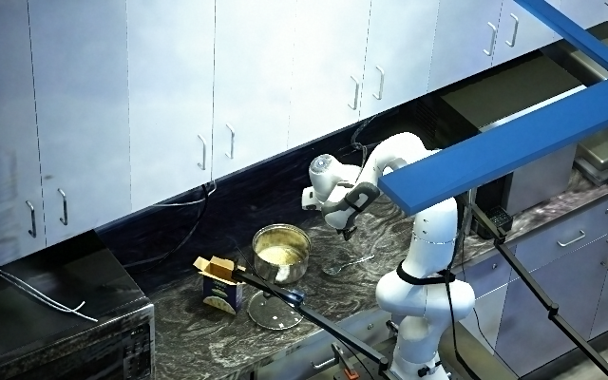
the cupboard door near <180, 155> z-depth	3.94 m
the silver pot near <275, 232> camera depth	4.49 m
farthest of pixel <223, 191> and pixel <162, 110>	pixel <223, 191>
